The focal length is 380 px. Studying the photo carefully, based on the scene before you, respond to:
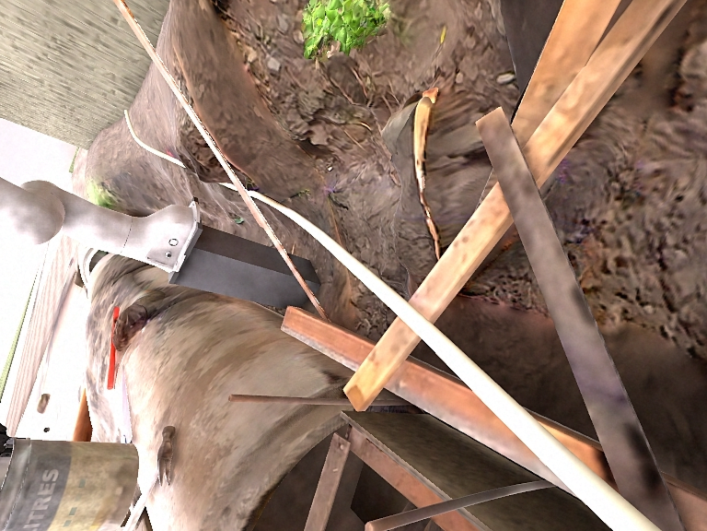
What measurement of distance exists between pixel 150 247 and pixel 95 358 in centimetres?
123.4

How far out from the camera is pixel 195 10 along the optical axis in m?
1.049

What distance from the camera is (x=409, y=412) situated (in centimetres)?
100.1

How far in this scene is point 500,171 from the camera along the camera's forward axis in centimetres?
43.0

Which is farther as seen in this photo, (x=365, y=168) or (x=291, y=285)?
(x=291, y=285)

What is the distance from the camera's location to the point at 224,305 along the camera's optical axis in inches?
58.67

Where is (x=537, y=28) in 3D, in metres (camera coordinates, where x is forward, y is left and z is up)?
(0.503, -0.242, 0.313)

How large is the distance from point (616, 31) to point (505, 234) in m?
0.411

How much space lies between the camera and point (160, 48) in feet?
4.482

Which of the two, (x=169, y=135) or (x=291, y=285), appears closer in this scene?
(x=291, y=285)

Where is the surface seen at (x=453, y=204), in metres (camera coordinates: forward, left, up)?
(0.766, -0.201, 0.123)

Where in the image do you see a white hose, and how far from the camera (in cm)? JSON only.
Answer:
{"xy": [602, 499], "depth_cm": 26.3}

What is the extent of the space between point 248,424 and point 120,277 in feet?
6.402

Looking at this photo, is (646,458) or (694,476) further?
(694,476)

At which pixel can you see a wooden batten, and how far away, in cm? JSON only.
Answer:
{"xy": [579, 318], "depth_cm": 35.7}

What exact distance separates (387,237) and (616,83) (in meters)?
0.662

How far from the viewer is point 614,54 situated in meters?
0.394

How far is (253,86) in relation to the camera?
1.083 metres

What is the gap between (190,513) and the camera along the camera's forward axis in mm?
775
